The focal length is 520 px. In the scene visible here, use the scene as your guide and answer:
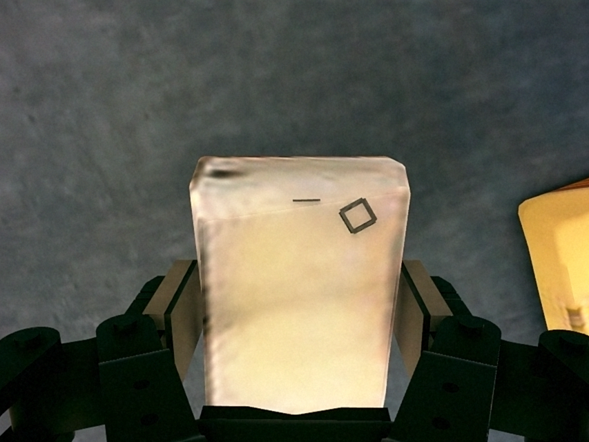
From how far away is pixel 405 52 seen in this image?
20.2 cm

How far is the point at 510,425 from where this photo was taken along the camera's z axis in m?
0.105

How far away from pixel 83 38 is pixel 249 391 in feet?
0.491

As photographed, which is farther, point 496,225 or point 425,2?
point 496,225

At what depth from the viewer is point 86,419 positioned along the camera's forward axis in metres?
0.106

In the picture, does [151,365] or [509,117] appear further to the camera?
[509,117]

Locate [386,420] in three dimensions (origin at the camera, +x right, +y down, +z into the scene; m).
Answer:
(0.015, 0.032, 0.083)

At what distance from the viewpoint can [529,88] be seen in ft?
0.676

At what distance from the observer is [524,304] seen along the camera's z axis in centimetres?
23.2

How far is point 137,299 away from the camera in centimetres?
13.3

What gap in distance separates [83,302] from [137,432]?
0.179 meters

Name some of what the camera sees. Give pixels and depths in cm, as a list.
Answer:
- white box (274, 296): 14.0 cm

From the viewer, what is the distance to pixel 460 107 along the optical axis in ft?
0.683

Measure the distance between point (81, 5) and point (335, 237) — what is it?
14.3cm

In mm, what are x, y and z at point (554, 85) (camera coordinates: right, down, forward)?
(102, -53, 206)

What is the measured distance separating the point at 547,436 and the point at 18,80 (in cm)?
21.6

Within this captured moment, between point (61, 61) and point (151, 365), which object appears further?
point (61, 61)

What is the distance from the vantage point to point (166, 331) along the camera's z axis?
0.117 m
